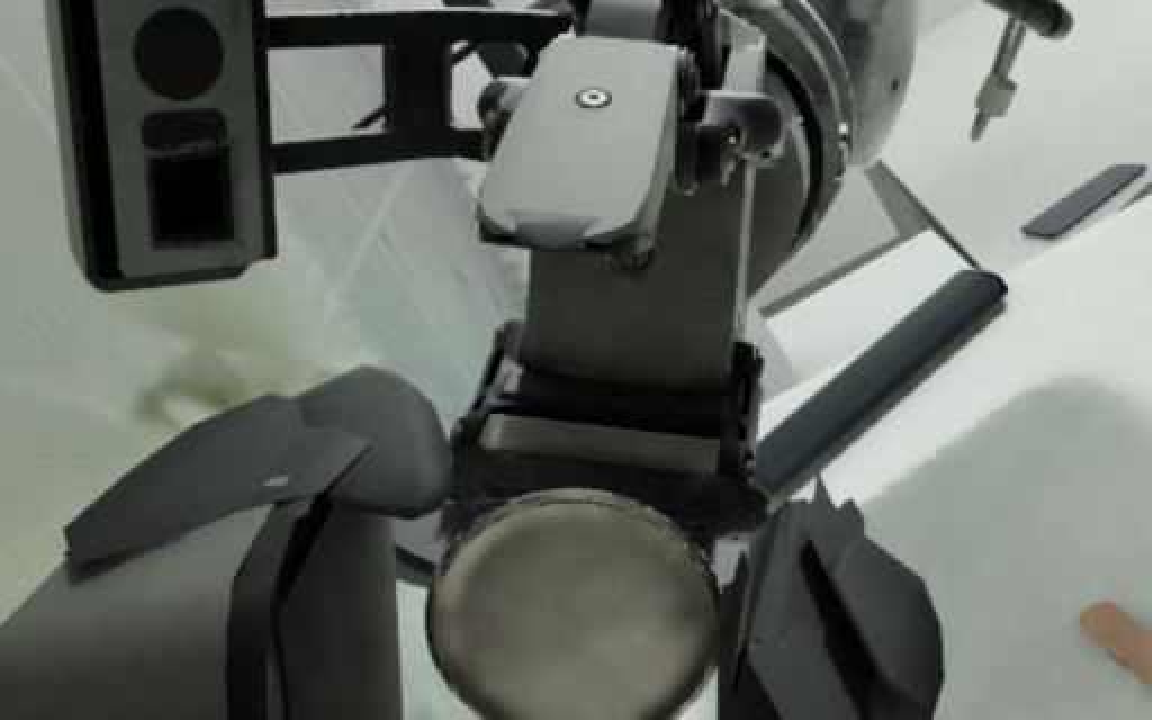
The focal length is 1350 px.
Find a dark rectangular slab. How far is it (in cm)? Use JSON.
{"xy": [1103, 185], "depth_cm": 134.1}
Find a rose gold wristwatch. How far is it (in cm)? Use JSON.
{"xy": [1099, 624], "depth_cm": 40.6}
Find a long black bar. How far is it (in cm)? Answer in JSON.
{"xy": [948, 302], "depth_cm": 61.4}
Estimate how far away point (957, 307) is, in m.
0.61
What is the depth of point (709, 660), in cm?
13.4
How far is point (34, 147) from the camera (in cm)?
42.2
